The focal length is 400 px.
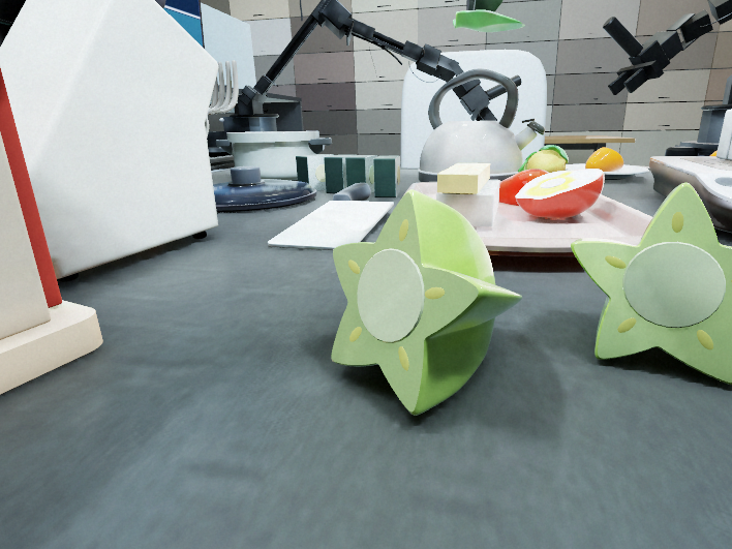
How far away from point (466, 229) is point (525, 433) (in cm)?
5.1

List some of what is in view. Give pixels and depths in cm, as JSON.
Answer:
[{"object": "white knife", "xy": [359, 220], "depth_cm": 26.4}, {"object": "pale toy kettle", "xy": [494, 138], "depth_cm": 40.7}, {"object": "green star fruit", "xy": [699, 303], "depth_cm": 9.6}]

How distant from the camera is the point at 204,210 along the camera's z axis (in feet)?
0.809

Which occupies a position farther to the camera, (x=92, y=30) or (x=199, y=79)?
(x=199, y=79)

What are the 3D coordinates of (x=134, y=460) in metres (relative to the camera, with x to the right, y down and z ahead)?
(-0.047, 0.038, 0.090)

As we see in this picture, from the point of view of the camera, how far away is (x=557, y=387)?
0.102 metres

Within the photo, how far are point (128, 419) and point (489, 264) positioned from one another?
10.1 centimetres

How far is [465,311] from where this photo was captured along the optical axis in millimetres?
81

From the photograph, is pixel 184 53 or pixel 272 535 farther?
pixel 184 53

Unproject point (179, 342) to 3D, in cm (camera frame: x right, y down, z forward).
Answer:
(-5.8, 2.1, 13.5)

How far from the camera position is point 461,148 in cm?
40.9

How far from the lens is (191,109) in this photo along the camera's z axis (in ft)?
0.753

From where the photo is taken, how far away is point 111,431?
0.099 m

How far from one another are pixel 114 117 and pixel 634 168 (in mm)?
531

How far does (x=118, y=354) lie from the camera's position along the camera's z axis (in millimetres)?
131

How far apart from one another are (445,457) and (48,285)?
13.0 centimetres

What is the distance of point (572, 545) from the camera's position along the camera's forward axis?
0.215 feet

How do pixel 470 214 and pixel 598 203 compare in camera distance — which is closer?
pixel 470 214
